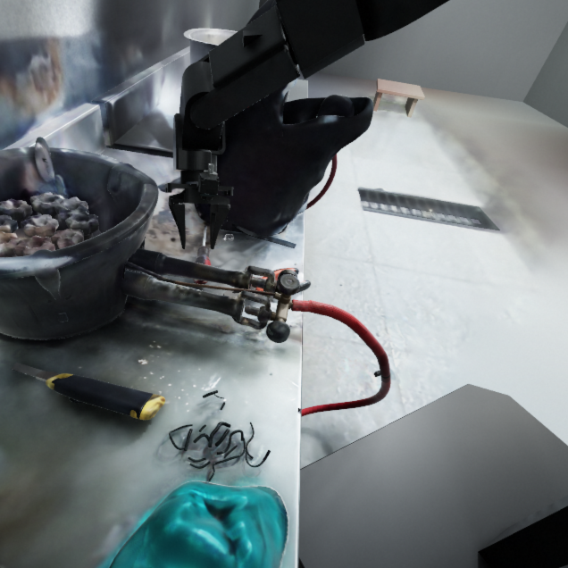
1. How much depth separates the red hose seen at column 354, row 325 from the surface at column 408, row 440?
~13.0 cm
2. What's the extra depth of the surface at column 243, row 249 beyond the knife seen at column 103, row 394?
~35.7 cm
3. Depth reading at the surface at column 276, row 417?
~45.9 cm
4. What's the distance from my viewpoint to the surface at column 255, row 76?
~48.1 cm
5. The surface at column 522, row 390 — depth?
~121.6 cm
6. From the camera, how far is the surface at column 59, row 134?
~80.4 cm
7. I'm wondering how far the knife seen at column 103, row 394 is from the red hose seen at column 354, row 325.
~37.3 cm
